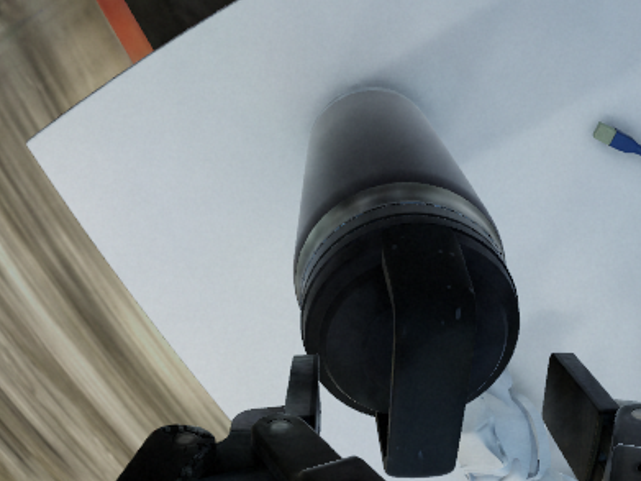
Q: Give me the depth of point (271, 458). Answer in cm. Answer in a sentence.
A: Point (271, 458) sits 10.6 cm from the camera.
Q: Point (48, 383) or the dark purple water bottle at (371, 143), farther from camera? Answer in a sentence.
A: For point (48, 383) versus the dark purple water bottle at (371, 143), the deeper object is point (48, 383).
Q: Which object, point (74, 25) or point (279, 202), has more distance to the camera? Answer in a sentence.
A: For point (74, 25) versus point (279, 202), the deeper object is point (74, 25).
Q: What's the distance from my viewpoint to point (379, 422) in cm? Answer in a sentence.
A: Seen from the camera, point (379, 422) lies at a depth of 20.0 cm.
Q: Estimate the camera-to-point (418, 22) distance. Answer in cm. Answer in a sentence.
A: Along the camera's viewing axis, point (418, 22) is 37.7 cm out.
